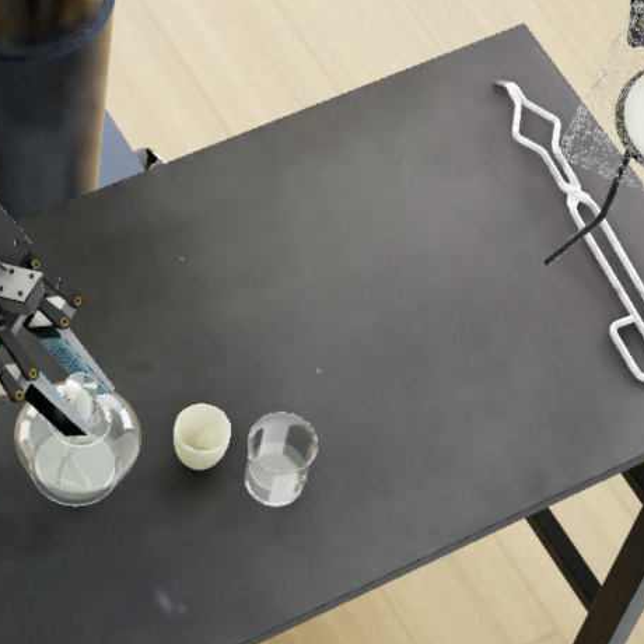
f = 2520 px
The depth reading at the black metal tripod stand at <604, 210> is 1.85 meters.
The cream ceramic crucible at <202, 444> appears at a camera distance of 1.92 meters.
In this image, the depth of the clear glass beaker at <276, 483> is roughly 1.87 meters.
